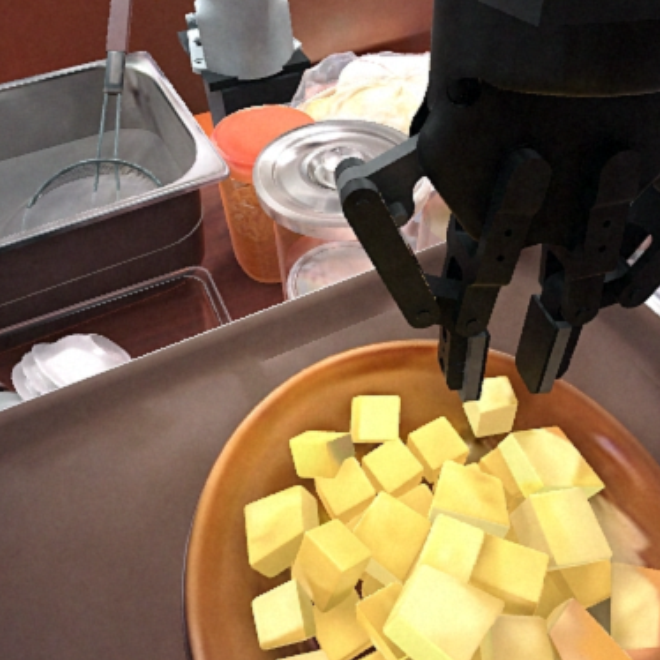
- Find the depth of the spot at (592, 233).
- ~16.2cm
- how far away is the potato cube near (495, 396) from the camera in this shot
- ~22.9cm
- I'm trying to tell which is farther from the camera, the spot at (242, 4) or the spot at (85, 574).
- the spot at (242, 4)
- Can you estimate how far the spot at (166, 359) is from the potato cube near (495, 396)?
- ~16.6cm
